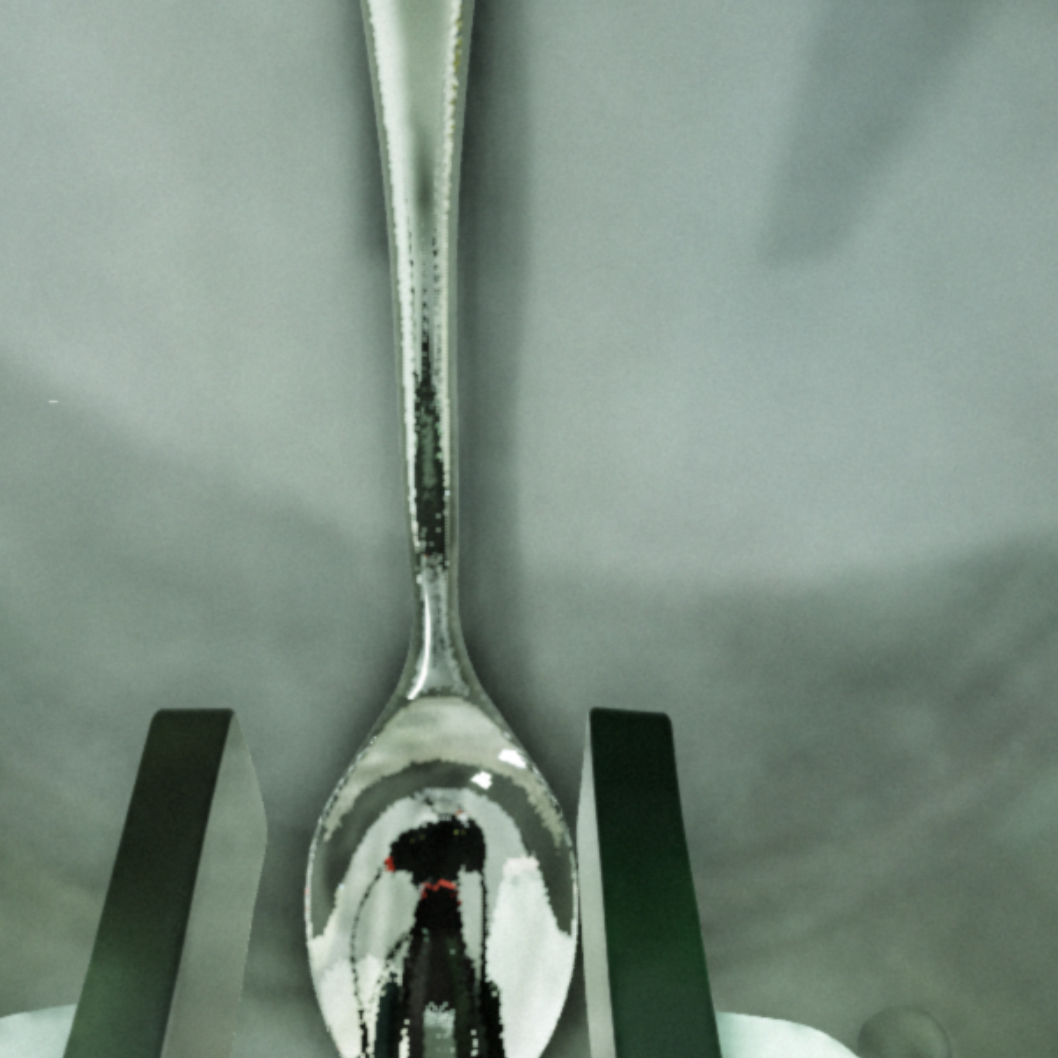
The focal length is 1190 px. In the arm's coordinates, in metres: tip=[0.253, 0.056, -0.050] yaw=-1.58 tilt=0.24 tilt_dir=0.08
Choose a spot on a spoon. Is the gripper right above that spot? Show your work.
Spoon: at (470, 812)
Spot straight below the gripper: (434, 651)
Offset right in the picture ≈ 0.003 m
Offset up in the picture ≈ -0.032 m
Picture right, in the arm's axes = (cos(yaw), sin(yaw)) = (cos(-1.58), sin(-1.58)) = (-0.009, -1.000)
Picture up, in the arm's axes = (-sin(yaw), cos(yaw)) = (1.000, -0.009)
Move = offset right × picture right + offset up × picture up = 0.003 × (-0.009, -1.000) + (-0.032) × (1.000, -0.009) = (-0.032, -0.003) m
Goal = tip + move = (0.253, 0.056) + (-0.032, -0.003) = (0.221, 0.053) m
Distance to move = √((-0.032)² + (-0.003)²) = 0.032 m
Lined up (within 0.02 m)? 0.032 ≥ 0.02, so no
